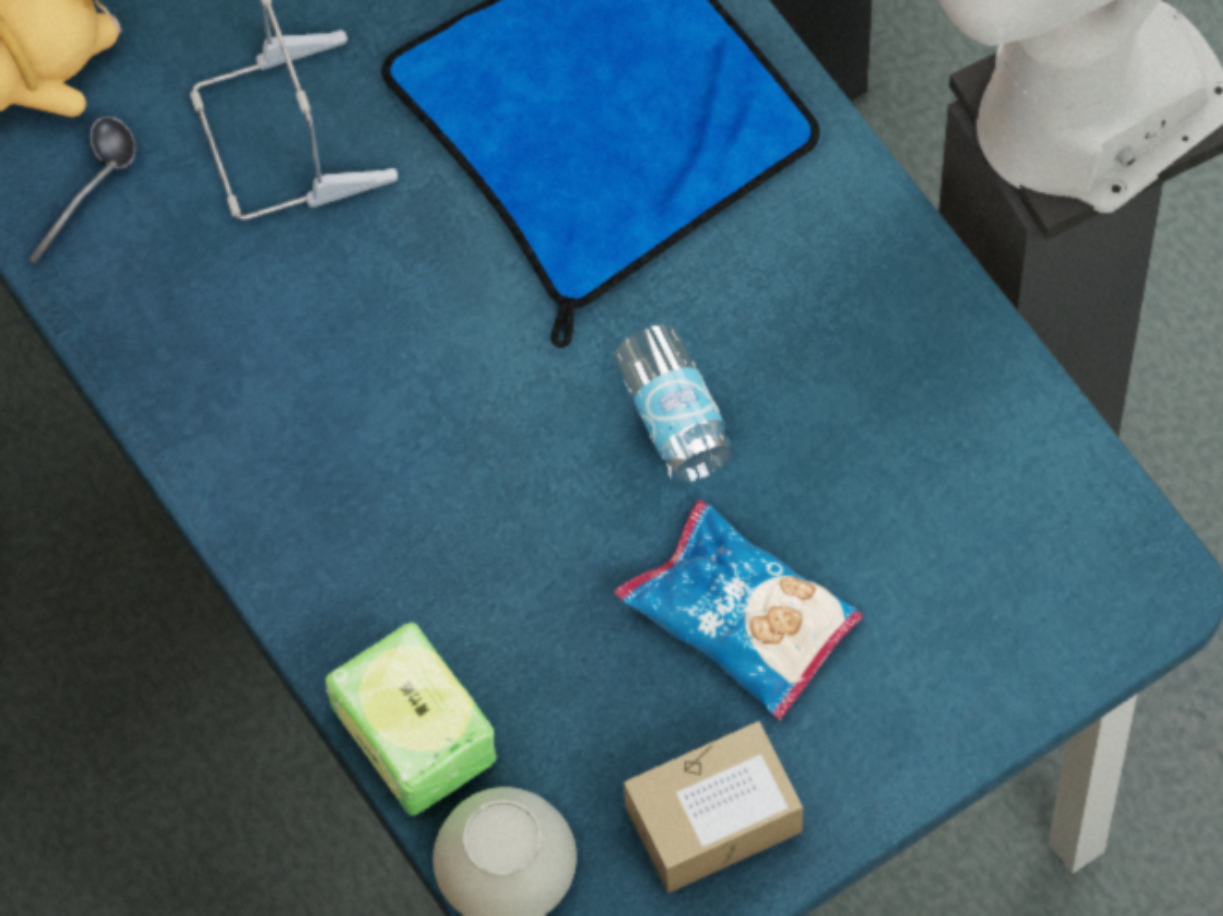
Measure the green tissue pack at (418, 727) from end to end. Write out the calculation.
Actual size ~ 13.6 cm
Opposite edges: (364, 649), (459, 786)
Size in pixels = sqrt((459 - 364)**2 + (786 - 649)**2) = 167 px
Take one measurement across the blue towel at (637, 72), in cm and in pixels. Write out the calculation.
Actual size ~ 27.6 cm
Opposite edges: (485, 194), (721, 5)
Size in pixels = sqrt((721 - 485)**2 + (194 - 5)**2) = 302 px
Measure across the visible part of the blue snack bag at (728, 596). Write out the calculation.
Actual size ~ 15.6 cm
Opposite edges: (673, 555), (819, 665)
Size in pixels = sqrt((819 - 673)**2 + (665 - 555)**2) = 183 px
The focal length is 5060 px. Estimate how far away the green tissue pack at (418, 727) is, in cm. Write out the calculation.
Distance = focal length * actual size / size in pixels = 5060 * 13.6 / 167 = 412.1 cm
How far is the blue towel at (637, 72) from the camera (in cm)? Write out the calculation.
Distance = focal length * actual size / size in pixels = 5060 * 27.6 / 302 = 462.4 cm
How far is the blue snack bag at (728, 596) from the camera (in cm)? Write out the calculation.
Distance = focal length * actual size / size in pixels = 5060 * 15.6 / 183 = 431.3 cm
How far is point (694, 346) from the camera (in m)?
4.330
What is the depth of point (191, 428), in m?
4.298
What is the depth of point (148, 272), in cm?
436.3
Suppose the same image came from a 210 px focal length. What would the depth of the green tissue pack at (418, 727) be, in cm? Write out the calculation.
Distance = focal length * actual size / size in pixels = 210 * 13.6 / 167 = 17.1 cm
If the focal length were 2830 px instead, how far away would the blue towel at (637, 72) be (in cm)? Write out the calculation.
Distance = focal length * actual size / size in pixels = 2830 * 27.6 / 302 = 258.6 cm
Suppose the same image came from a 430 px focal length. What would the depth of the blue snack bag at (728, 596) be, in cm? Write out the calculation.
Distance = focal length * actual size / size in pixels = 430 * 15.6 / 183 = 36.7 cm
